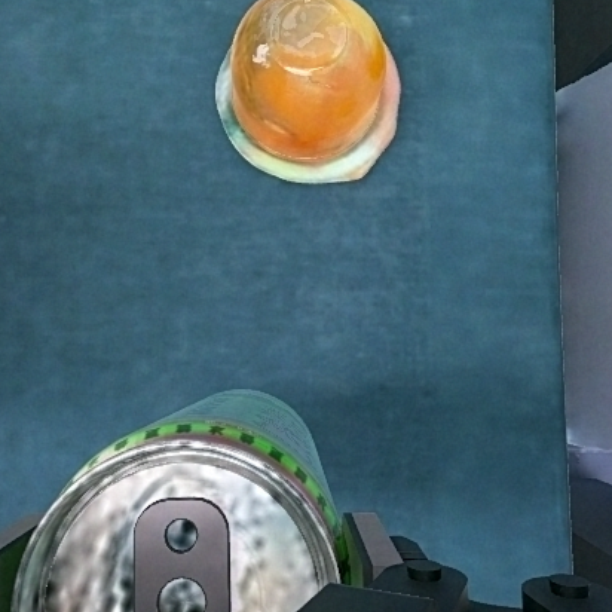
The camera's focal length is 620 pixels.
Looking through the camera, the orange jelly cup at (312, 77) is about 253 mm away.
The Euclidean distance from the orange jelly cup at (312, 77) to the point at (351, 153) measures 60 mm.
Relative to the camera, the point at (400, 127) sits at a depth of 311 mm.
